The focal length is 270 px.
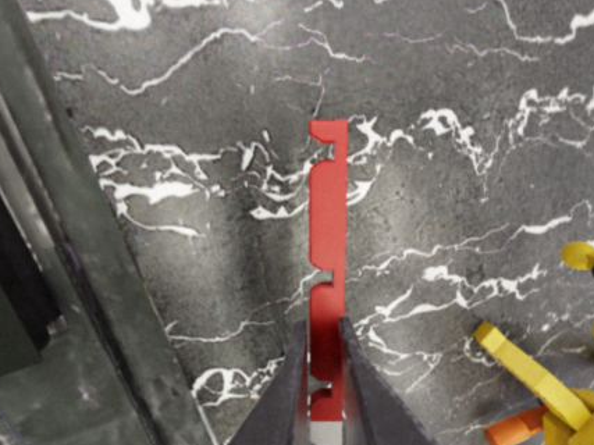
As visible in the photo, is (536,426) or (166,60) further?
(536,426)

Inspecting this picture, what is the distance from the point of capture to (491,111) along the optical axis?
18.2cm

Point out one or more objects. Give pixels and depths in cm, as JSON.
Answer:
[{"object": "notched red bar", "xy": [327, 188], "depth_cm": 10.8}]

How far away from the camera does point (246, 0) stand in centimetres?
14.5

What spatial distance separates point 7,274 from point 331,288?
0.492 feet

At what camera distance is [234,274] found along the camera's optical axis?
0.17 metres

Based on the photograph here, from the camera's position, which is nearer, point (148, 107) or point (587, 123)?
point (148, 107)

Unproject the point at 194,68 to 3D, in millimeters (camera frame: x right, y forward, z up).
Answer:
(-53, 147, 81)

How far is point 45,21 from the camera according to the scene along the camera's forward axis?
0.13m

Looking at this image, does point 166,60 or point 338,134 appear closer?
point 338,134

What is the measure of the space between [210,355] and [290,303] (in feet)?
0.19

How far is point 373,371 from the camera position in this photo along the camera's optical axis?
0.288ft

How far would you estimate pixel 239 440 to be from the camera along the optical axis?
0.07 metres

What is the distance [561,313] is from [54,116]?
39.4 cm

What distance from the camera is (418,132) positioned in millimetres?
175

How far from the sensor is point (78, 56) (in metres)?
0.14

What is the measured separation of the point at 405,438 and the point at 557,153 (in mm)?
242

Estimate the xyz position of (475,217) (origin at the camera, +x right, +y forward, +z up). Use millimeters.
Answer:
(133, 195, 4)
